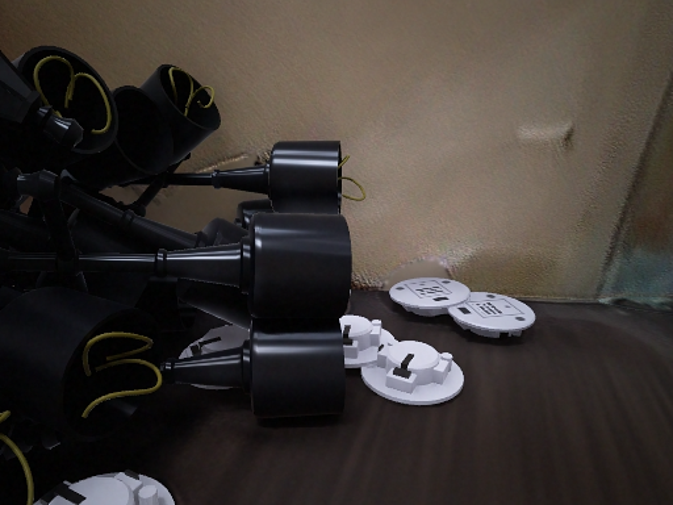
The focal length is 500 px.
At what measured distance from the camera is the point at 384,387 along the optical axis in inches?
7.15

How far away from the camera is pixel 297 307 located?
0.15m

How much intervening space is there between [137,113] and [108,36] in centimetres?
6.8

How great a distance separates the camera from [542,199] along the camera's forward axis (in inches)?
9.61

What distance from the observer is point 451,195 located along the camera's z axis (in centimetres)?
24.6

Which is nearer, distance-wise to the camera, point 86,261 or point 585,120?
point 86,261

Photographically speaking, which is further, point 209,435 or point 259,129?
point 259,129

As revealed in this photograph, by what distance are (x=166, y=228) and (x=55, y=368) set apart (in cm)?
6.9

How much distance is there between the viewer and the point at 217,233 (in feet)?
0.56

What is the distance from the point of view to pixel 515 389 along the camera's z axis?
7.36 inches

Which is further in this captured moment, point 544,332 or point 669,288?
point 669,288

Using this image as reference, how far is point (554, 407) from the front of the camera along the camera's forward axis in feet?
0.58

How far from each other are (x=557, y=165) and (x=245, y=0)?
0.16m

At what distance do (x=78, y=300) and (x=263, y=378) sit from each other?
0.06 meters

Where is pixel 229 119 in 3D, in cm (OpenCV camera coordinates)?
(-5.2, -6.4, 24.3)

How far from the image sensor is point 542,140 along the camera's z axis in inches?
9.09

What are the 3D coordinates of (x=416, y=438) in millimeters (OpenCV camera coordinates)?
(25, 59, 160)
